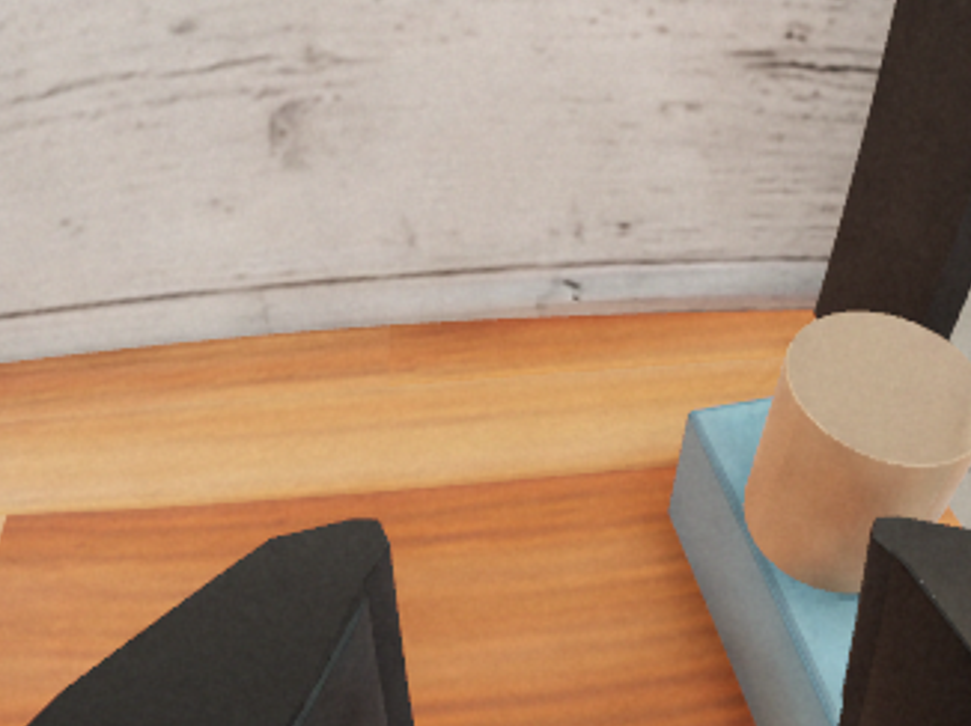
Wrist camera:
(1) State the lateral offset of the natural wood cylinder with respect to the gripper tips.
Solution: Right by 3.1 cm
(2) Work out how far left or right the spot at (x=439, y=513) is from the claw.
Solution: Left by 3.2 cm
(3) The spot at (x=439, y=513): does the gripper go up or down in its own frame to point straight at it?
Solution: Down
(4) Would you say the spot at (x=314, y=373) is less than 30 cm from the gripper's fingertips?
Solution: Yep
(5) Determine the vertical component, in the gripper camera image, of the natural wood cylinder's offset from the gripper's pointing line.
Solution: Up by 0.9 cm
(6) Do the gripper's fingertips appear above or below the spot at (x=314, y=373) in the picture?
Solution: Below
